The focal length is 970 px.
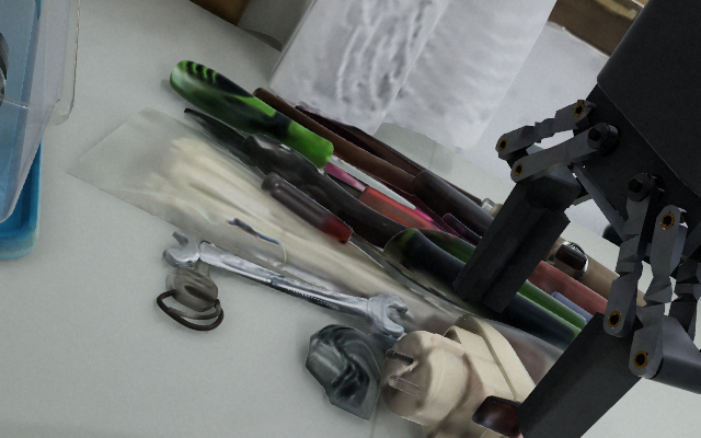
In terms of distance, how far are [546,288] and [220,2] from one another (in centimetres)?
29.9

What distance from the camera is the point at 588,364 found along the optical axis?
13.36 inches

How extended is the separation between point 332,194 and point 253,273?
93mm

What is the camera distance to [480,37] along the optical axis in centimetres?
60.8

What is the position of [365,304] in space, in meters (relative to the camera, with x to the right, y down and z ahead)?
(0.007, 0.039, 0.439)

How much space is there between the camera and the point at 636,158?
349mm

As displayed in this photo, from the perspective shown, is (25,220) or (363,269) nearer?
(25,220)

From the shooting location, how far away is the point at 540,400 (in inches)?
14.06

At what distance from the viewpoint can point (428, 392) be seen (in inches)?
14.71

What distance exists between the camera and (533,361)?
1.490 ft

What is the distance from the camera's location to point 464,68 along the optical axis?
0.616 metres

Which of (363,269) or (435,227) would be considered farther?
(435,227)

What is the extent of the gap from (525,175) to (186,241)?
14.5 cm

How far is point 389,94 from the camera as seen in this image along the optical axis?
60.4 centimetres

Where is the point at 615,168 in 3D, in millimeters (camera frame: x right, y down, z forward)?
(98, -19, 357)

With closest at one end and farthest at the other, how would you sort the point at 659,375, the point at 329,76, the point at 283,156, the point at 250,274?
the point at 659,375
the point at 250,274
the point at 283,156
the point at 329,76

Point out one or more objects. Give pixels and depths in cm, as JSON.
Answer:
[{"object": "silver open-end wrench", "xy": [184, 254], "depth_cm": 40.6}, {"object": "red clear screwdriver", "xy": [342, 229], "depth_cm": 47.0}]
